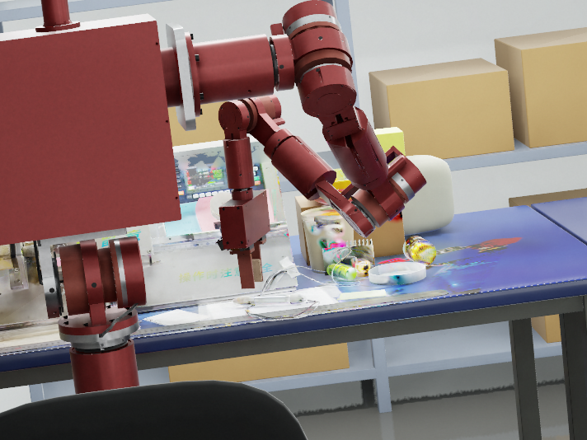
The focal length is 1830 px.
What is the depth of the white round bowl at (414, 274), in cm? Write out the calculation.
Real size: about 10.1 cm
Edges: (368, 276), (425, 270)
Size in the image = sqrt((425 - 368)^2 + (276 - 270)^2) = 57 px
Depth = focal length * real size / size in the image = 1830 * 10.1 / 57 = 324.3 cm
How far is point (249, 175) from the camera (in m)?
3.12
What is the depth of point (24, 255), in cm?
324.5
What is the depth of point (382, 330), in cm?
316.8
